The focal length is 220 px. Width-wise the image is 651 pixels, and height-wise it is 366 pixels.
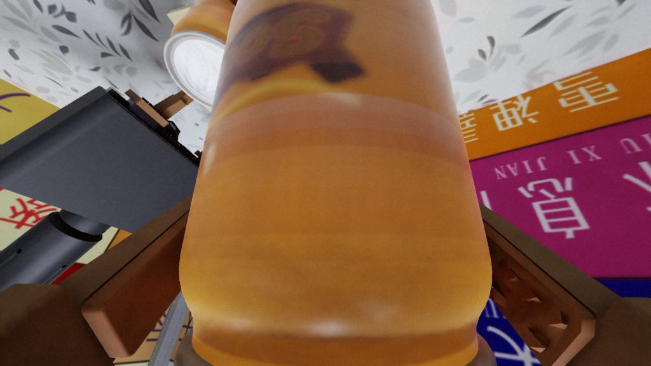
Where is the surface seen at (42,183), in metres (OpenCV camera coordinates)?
(-0.201, 0.001, 0.155)

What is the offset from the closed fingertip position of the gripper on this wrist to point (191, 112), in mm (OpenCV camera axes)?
(-260, -146, 353)

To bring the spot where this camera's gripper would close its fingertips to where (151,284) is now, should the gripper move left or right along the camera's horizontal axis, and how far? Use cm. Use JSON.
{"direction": "left", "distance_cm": 3.3}

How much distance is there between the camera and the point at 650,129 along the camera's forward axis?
9.32 inches

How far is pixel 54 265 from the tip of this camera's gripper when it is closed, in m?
0.27

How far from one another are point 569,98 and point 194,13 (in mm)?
439

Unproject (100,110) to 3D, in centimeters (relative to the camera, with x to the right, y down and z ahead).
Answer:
(-16.7, -5.4, 16.1)

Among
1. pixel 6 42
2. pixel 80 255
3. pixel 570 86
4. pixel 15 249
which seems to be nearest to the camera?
pixel 15 249

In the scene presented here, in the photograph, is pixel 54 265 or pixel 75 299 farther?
pixel 54 265

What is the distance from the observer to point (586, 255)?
22.1 cm

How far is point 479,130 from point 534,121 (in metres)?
0.06

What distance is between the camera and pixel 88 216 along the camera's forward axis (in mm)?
182

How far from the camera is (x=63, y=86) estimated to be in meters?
0.39

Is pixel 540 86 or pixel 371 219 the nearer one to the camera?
pixel 371 219

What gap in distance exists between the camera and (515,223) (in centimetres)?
26.7

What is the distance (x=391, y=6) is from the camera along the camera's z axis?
4.0 cm

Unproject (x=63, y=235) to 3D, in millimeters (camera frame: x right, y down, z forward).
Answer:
(-218, 44, 181)

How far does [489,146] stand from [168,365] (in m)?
0.80

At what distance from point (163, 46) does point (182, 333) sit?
61.6 cm

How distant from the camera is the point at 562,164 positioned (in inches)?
10.49

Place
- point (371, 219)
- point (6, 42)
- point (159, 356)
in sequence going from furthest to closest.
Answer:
point (159, 356) → point (6, 42) → point (371, 219)

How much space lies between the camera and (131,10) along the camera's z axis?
0.28 m

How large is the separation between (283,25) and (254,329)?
47 millimetres

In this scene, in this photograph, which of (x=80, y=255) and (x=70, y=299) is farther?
(x=80, y=255)

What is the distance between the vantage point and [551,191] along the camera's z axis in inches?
10.28

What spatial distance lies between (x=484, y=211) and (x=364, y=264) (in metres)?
0.05

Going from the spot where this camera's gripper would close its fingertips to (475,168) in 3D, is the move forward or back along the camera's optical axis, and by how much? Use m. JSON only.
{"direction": "forward", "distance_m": 0.258}
